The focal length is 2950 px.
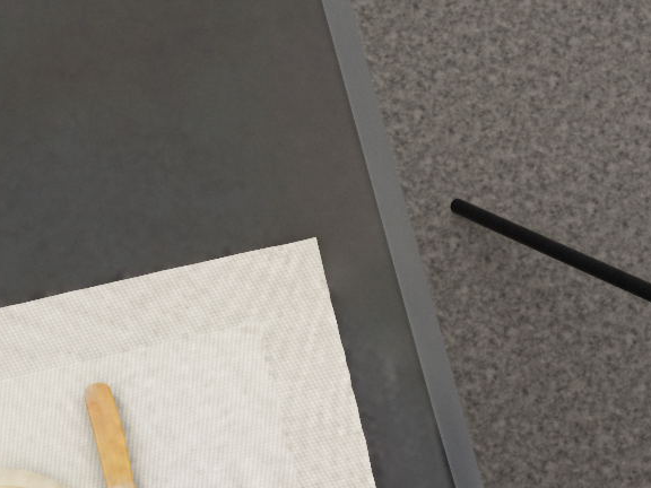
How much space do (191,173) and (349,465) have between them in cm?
19.9

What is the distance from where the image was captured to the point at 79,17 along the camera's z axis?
1.752 m

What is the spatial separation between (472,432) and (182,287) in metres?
0.850

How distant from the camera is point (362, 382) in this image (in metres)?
1.671

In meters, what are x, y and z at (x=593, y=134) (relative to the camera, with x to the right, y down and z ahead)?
(0.235, -0.095, 2.589)

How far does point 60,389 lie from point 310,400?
0.467 feet

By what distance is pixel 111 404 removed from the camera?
1659 mm

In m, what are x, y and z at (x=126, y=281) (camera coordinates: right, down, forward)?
(-0.115, 0.022, 1.695)

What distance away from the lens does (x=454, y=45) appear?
262.2 centimetres

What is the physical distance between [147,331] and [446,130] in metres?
0.947

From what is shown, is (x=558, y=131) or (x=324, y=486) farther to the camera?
(x=558, y=131)

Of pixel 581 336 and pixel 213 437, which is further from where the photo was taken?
pixel 581 336

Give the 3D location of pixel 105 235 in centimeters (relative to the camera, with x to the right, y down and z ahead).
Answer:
(-12.7, -0.5, 170.6)

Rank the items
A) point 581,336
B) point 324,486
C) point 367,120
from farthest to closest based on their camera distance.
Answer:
point 581,336, point 367,120, point 324,486

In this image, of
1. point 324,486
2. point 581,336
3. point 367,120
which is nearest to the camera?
point 324,486

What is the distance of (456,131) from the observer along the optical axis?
259.5 cm

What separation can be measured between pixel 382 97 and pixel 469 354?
0.815ft

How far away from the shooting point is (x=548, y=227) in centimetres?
256.3

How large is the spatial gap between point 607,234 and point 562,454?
0.201 metres

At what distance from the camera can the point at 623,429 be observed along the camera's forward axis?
2501mm

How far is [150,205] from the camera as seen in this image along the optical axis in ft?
5.614

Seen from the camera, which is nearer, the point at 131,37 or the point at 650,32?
the point at 131,37

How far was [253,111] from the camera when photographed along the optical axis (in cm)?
172.7
